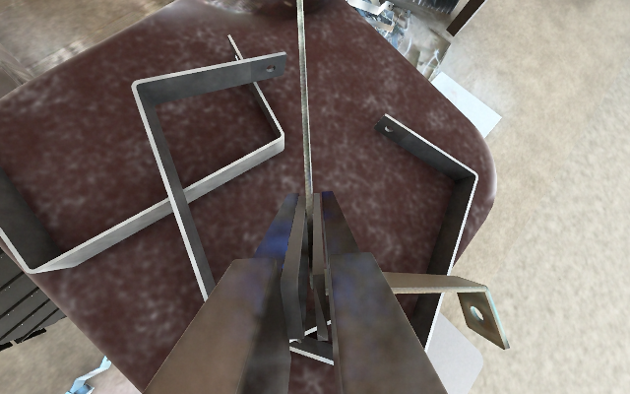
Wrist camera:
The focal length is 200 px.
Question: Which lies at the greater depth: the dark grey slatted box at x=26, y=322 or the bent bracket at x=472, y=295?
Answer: the dark grey slatted box

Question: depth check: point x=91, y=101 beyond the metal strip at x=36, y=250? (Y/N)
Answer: Y

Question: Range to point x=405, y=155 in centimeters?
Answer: 15.3 centimetres

